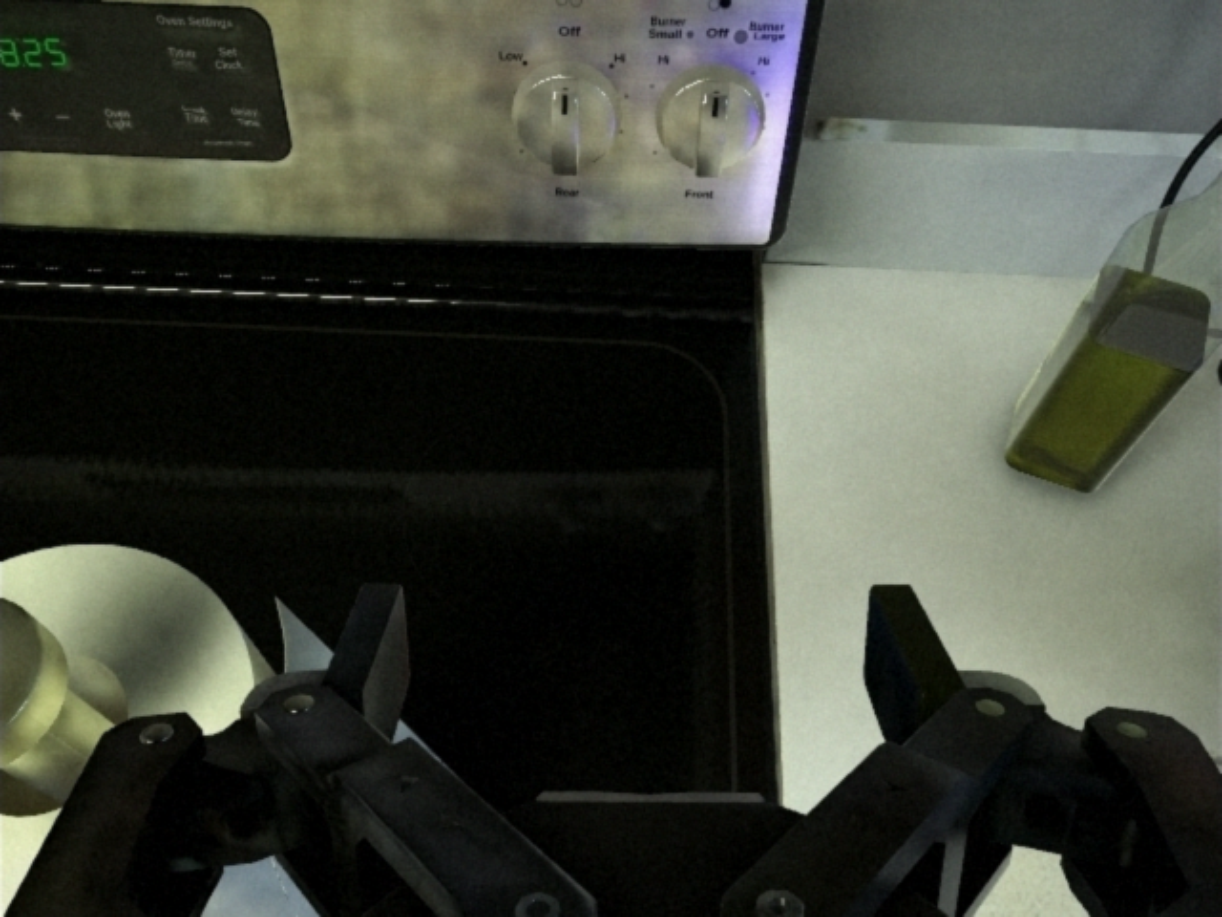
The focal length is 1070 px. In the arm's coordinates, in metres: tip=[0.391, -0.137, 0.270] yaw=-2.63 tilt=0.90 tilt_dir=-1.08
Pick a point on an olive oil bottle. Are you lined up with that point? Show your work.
Olive oil bottle: at (1106, 405)
Where the gripper would land, going straight down: (598, 893)
Error right in the picture: about 0.267 m
Error up in the picture: about 0.231 m
Picture right, in the arm's axes = (cos(yaw), sin(yaw)) = (cos(-2.63), sin(-2.63)) = (-0.872, -0.490)
Picture up, in the arm's axes = (-sin(yaw), cos(yaw)) = (0.490, -0.872)
Move = error right * picture right + error up * picture up = 0.267 * (-0.872, -0.490) + 0.231 * (0.490, -0.872) = (-0.120, -0.332) m
Target = tip + move = (0.391, -0.137) + (-0.120, -0.332) = (0.271, -0.469) m
Distance to move = sqrt((-0.120)^2 + (-0.332)^2) = 0.353 m
Lined up (within 0.02 m)? 0.353 >= 0.02, so no
